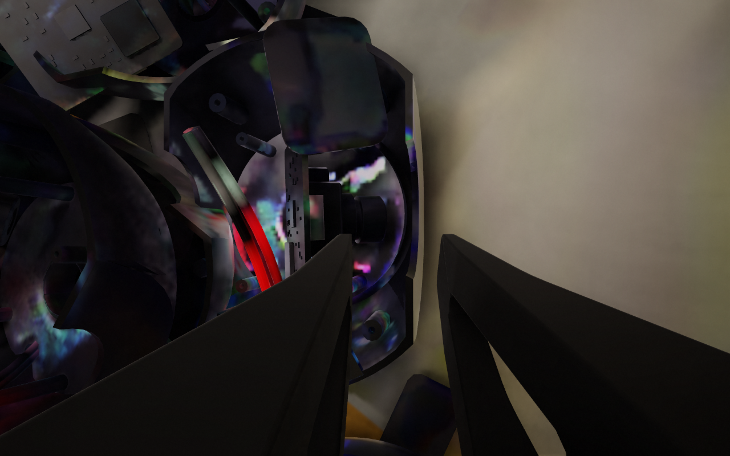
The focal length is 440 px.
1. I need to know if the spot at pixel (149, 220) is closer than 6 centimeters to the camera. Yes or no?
no
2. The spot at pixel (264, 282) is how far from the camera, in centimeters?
about 12.6 centimeters
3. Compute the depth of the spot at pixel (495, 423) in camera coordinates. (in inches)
about 3.0 inches
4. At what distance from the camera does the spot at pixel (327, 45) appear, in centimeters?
about 11.8 centimeters
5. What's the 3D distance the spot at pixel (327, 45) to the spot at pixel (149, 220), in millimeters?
about 64 millimeters
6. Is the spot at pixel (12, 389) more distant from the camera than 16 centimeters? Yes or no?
no
